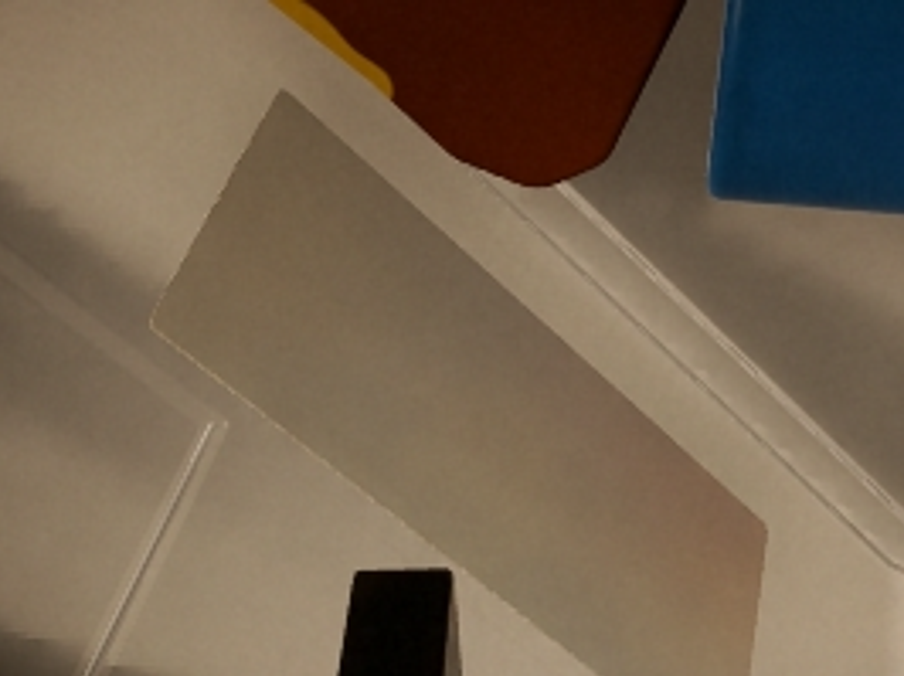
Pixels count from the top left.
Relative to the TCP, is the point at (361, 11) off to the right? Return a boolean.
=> false
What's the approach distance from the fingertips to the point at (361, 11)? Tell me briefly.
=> 8.7 cm ahead.
